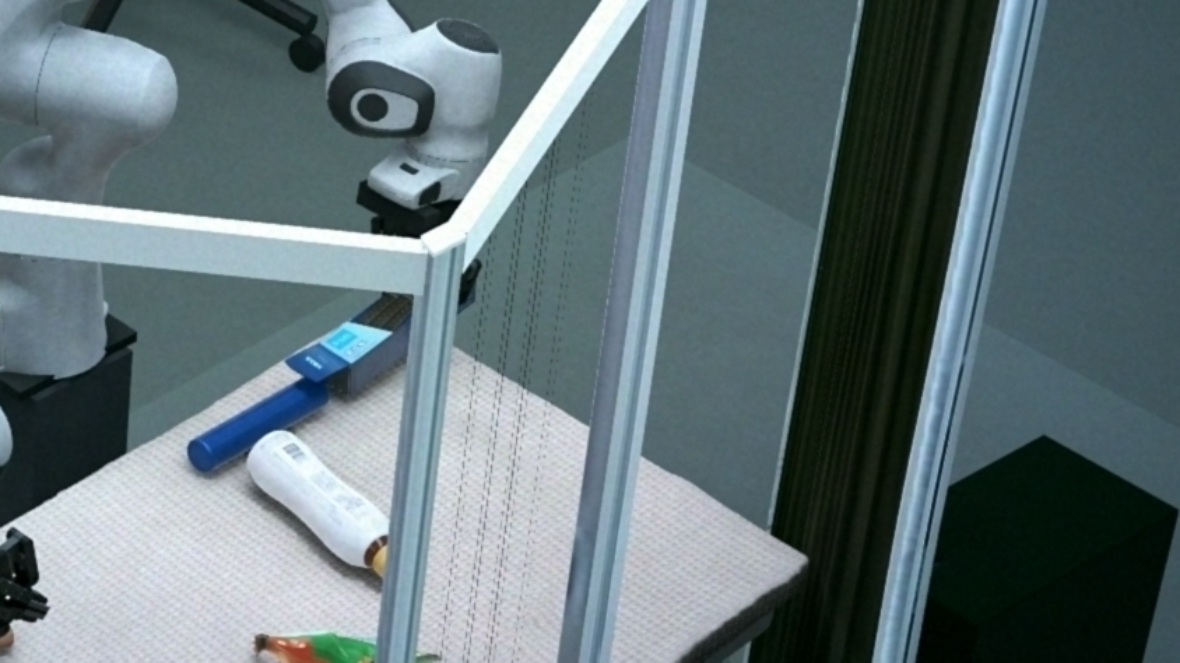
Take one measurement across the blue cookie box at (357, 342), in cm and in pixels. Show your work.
True span ≈ 6.5 cm
Endpoints: (345, 323), (378, 374)
Apparent span = √((378 - 345)² + (374 - 323)²) = 61 px
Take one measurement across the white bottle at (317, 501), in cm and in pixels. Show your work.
True span ≈ 5.5 cm
Endpoints: (302, 519), (338, 478)
Apparent span = √((338 - 302)² + (519 - 478)²) = 55 px
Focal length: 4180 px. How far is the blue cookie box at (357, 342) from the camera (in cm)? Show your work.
Depth = focal length × true span / apparent span = 4180 × 6.5 / 61 = 445.4 cm
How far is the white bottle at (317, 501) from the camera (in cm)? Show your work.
Depth = focal length × true span / apparent span = 4180 × 5.5 / 55 = 418.0 cm
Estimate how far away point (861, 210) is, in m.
4.232
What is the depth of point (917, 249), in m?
3.984
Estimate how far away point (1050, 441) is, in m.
5.087
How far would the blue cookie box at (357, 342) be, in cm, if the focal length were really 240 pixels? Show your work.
Depth = focal length × true span / apparent span = 240 × 6.5 / 61 = 25.6 cm
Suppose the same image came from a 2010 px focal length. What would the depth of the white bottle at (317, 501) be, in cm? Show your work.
Depth = focal length × true span / apparent span = 2010 × 5.5 / 55 = 201.0 cm
